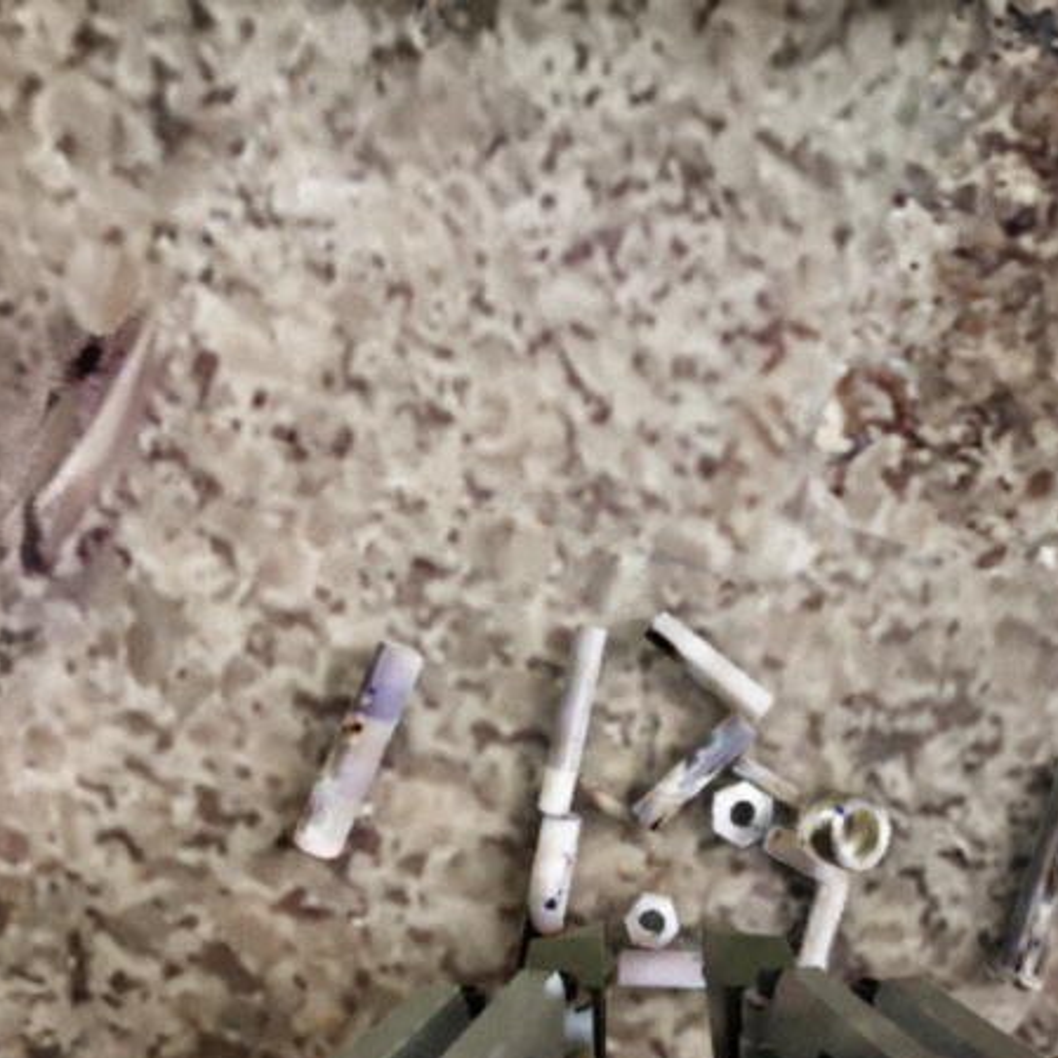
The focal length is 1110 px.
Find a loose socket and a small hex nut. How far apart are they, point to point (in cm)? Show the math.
Loose socket: at (847, 832), depth ≈ 23.3 cm
Small hex nut: at (646, 939), depth ≈ 23.0 cm
Gap across the image ≈ 4.7 cm
Depth gap = 23.3 - 23.0 = 0.3 cm
Straight-line distance = sqrt(gap across the image^2 + depth gap^2) = sqrt(4.7^2 + 0.3^2) = 4.7 cm
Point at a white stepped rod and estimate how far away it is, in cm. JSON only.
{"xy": [536, 920], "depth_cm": 22.6}
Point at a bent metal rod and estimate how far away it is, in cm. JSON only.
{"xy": [835, 887], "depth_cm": 23.1}
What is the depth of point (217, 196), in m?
0.235
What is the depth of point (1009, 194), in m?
0.242
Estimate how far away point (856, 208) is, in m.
0.240
